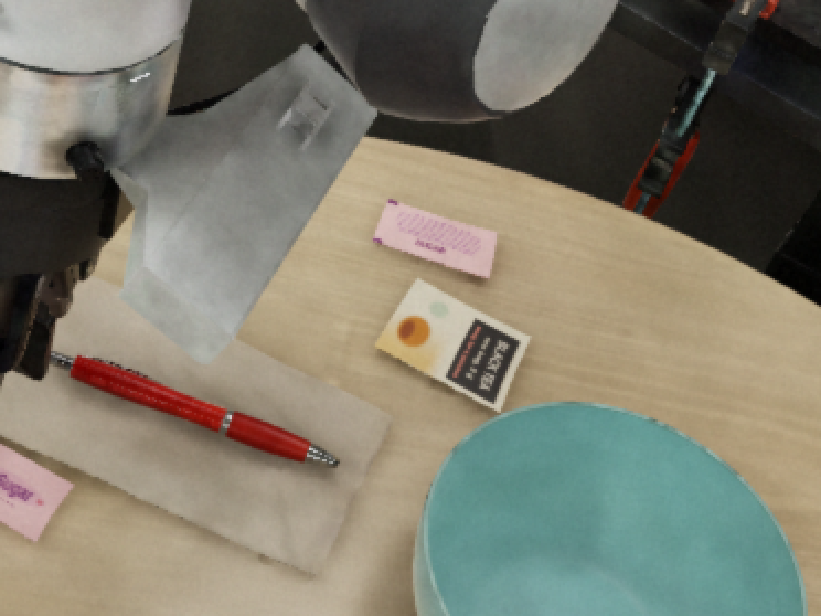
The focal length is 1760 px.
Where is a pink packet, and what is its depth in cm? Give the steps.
Pixel: (475, 257)
Endpoints: (380, 220), (494, 256)
Span in the image = √((494 − 380)² + (256 − 220)²) = 120 px
Actual span ≈ 6.2 cm
Distance = focal length × actual span ÷ span in the image = 1760 × 6.2 ÷ 120 = 90.9 cm
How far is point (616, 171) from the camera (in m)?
2.149
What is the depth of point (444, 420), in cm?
84.4
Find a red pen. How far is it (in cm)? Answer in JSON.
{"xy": [208, 416], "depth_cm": 78.5}
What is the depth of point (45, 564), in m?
0.731
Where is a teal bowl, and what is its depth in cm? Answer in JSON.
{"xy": [636, 614], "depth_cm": 80.0}
